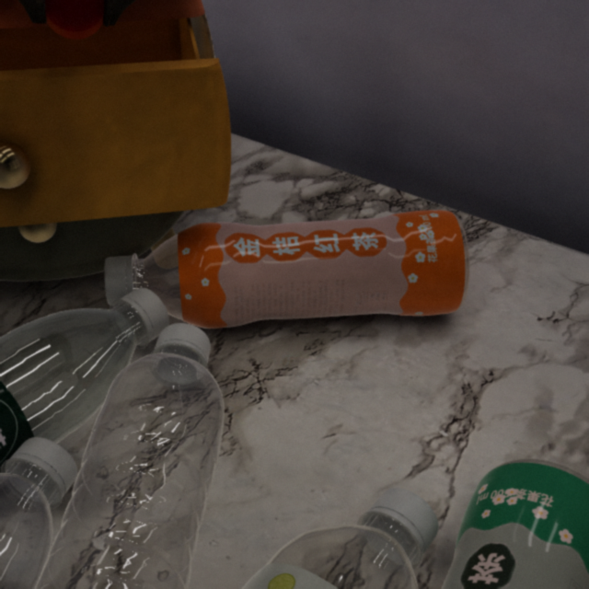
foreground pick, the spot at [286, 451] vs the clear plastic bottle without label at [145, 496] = the clear plastic bottle without label at [145, 496]
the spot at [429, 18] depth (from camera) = 26 inches
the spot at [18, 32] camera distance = 22 inches
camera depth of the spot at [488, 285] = 23 inches
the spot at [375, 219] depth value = 21 inches
